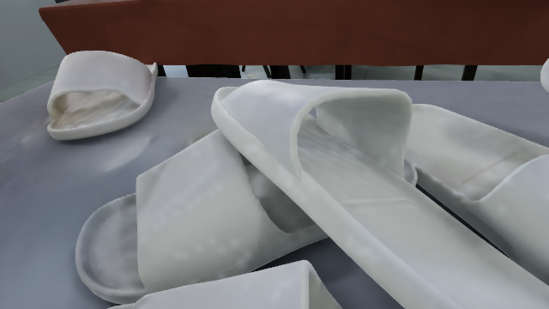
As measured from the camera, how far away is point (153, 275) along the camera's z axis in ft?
0.518

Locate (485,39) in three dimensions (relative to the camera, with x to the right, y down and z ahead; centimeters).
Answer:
(23.5, -12.7, 34.1)

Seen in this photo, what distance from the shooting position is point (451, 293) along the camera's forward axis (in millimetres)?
108

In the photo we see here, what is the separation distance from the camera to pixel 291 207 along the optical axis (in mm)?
200

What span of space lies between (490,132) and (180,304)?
254 mm

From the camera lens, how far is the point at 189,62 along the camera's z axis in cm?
46.7

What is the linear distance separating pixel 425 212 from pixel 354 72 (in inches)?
83.30

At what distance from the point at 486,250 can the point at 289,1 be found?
33.7 centimetres

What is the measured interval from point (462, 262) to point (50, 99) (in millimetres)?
398

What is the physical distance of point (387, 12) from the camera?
13.92 inches

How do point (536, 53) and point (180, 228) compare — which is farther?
point (536, 53)

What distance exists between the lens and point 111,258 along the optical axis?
18.3cm

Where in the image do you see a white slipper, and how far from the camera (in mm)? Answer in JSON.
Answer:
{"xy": [115, 103], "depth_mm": 382}

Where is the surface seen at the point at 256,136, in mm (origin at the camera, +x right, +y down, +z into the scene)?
(-9, -9, 165)

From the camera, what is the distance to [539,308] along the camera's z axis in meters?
0.124

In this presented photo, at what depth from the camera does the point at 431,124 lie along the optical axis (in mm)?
266

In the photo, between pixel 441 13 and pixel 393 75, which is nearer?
pixel 441 13
